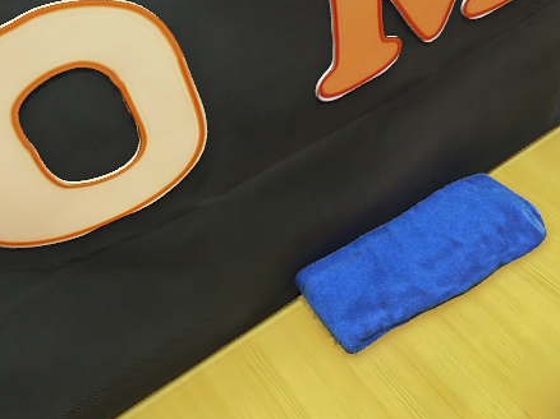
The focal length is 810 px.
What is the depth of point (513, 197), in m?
1.285
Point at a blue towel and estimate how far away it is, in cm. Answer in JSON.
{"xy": [428, 267], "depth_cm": 123.1}
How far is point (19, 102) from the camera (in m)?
0.783
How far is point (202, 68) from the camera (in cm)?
85.3
